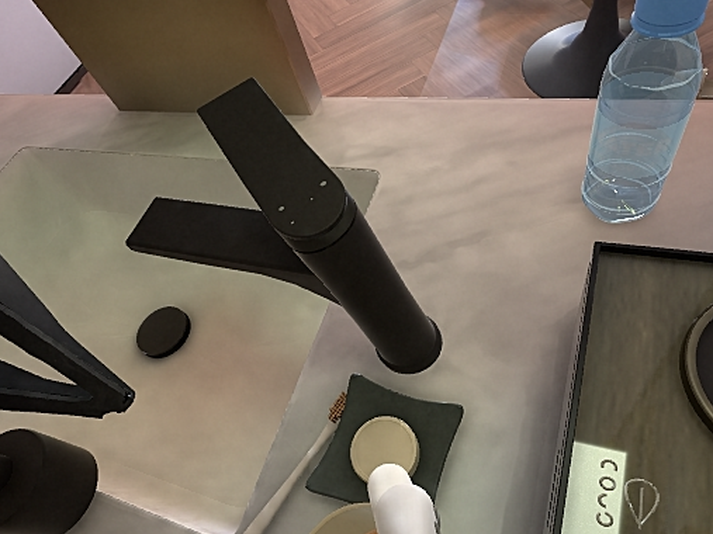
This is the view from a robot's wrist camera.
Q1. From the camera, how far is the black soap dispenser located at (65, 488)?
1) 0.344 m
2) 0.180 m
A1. 1) 0.344 m

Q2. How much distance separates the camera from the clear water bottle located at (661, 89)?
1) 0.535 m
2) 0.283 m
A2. 2) 0.283 m

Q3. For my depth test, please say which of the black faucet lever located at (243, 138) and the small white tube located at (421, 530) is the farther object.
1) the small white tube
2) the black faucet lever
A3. 2) the black faucet lever

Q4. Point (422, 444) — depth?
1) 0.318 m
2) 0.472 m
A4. 1) 0.318 m

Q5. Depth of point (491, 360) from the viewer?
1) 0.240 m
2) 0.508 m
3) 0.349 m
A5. 3) 0.349 m

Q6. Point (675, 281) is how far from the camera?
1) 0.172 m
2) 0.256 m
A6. 2) 0.256 m

